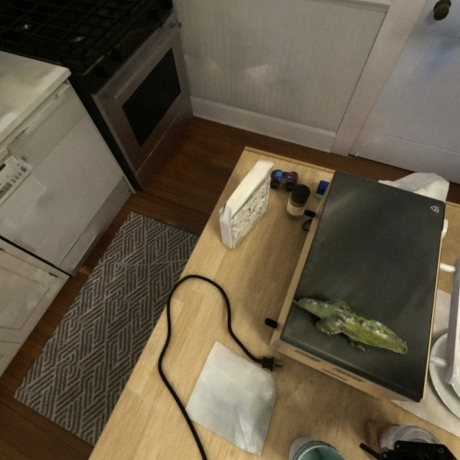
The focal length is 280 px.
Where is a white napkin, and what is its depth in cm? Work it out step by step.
Position in the image: (246, 406)
Edges: (199, 377), (270, 419)
Apparent span = sqrt((270 - 199)**2 + (419 - 377)**2) = 82 px
Real span ~ 16.2 cm
Distance from the camera = focal length * real span / apparent span = 280 * 16.2 / 82 = 55.3 cm
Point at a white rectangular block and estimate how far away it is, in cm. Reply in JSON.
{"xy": [246, 221], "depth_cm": 67.4}
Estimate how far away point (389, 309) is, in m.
0.436
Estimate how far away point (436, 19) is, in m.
1.128
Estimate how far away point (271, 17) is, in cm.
142.3
